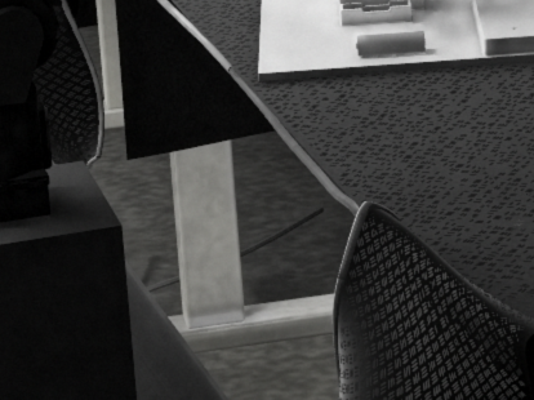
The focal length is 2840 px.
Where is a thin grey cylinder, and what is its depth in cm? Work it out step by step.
Pixel: (372, 45)
Endpoints: (356, 45), (425, 41)
Span in the image = sqrt((425 - 356)^2 + (45 - 41)^2) = 69 px
True span: about 5.2 cm
Distance from the camera = focal length * true span / span in the image = 2840 * 5.2 / 69 = 214.0 cm
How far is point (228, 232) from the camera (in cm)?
361.5
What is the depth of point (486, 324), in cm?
161.6
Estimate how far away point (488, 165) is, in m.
1.88
